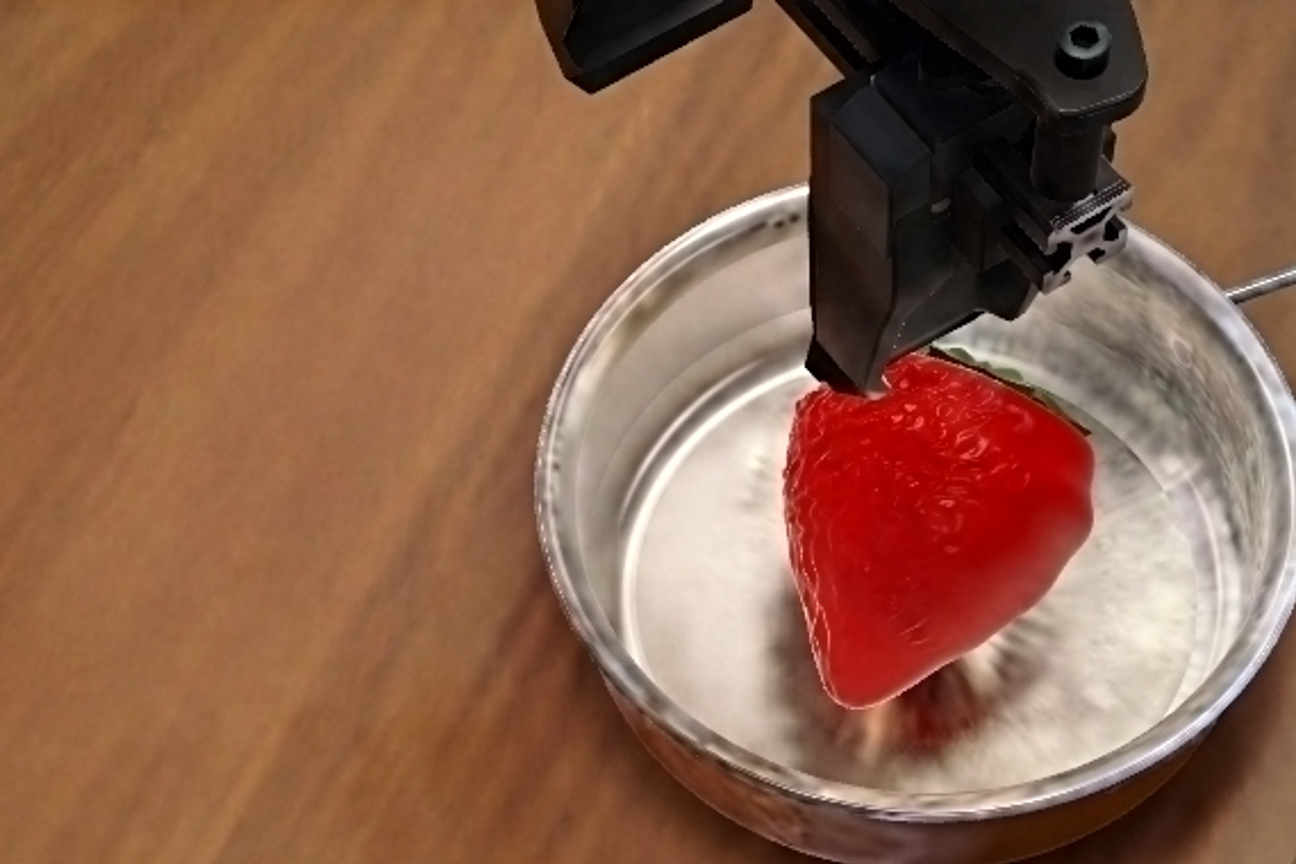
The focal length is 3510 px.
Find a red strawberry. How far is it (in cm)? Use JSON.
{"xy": [892, 576], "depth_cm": 42.9}
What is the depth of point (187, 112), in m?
0.51
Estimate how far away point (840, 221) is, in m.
0.35
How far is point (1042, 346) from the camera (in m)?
0.48
